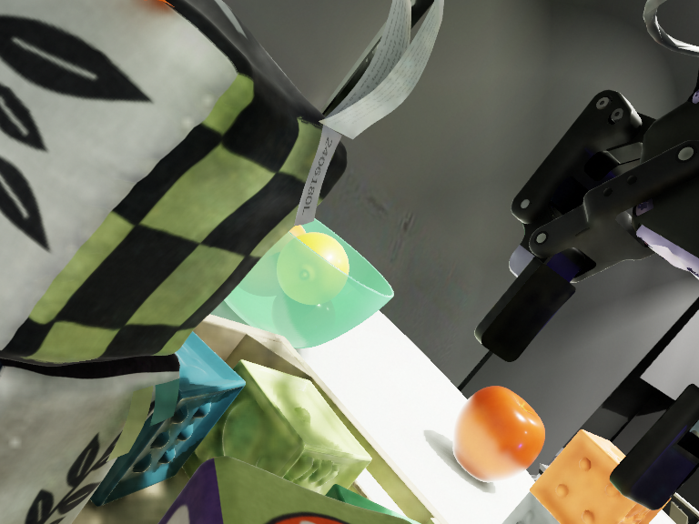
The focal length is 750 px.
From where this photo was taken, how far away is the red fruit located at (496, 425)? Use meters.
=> 0.610
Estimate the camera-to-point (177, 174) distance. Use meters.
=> 0.141
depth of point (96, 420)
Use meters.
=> 0.191
